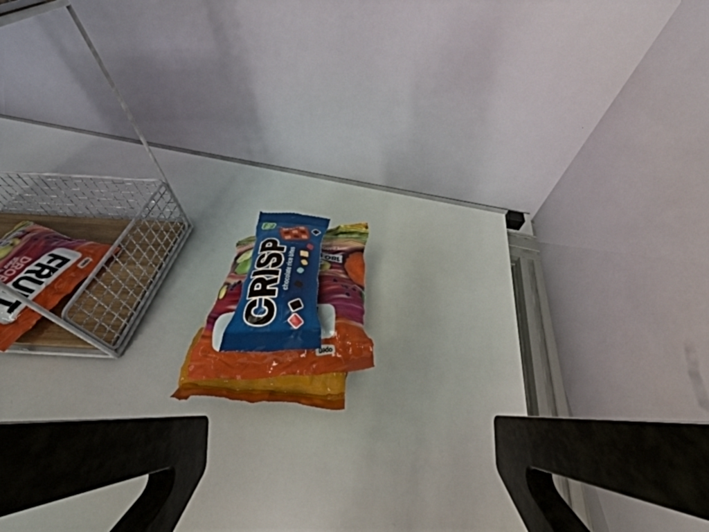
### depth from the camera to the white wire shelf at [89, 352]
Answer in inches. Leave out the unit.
11.2

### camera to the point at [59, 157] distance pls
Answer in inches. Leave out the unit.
19.7

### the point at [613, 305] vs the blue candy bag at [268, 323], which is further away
point at [613, 305]

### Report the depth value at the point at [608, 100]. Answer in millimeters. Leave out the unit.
328

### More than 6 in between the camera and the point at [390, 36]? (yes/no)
Yes.

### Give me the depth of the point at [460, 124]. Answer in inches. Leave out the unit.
15.3

